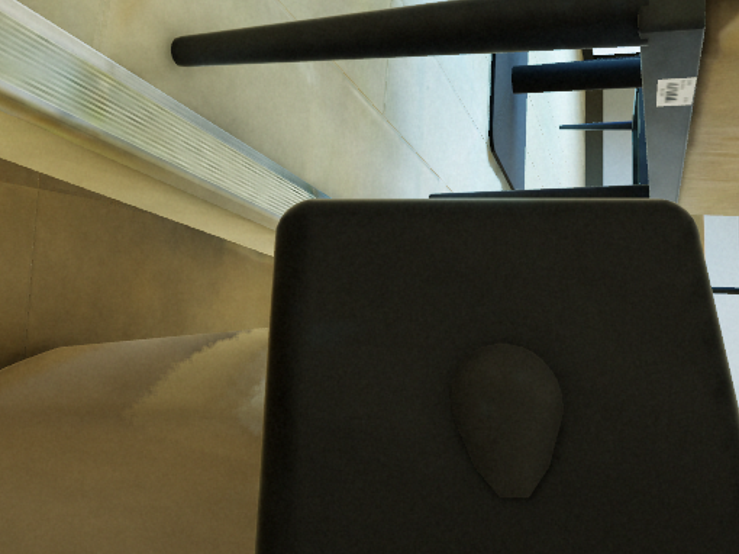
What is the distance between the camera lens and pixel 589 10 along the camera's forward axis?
1.135ft

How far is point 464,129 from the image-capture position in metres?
1.207

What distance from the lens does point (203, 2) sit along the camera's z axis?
1.523 feet

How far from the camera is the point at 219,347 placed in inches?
15.84

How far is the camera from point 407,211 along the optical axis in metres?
0.074

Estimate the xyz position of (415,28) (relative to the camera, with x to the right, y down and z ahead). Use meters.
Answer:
(0.023, -0.125, 0.377)

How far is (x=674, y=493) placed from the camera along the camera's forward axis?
64 mm

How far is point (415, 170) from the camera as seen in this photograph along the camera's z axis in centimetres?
93.6

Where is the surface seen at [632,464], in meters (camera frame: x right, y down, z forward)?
(0.021, 0.015, 0.064)

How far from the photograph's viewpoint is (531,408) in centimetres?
6.5

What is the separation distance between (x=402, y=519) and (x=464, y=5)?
345 millimetres

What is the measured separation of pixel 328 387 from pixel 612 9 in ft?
1.068

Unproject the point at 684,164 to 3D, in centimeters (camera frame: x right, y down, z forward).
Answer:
(25.9, -9.3, 62.8)

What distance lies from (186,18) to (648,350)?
432 mm

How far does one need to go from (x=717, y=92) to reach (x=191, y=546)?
352mm

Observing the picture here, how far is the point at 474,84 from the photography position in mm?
1280
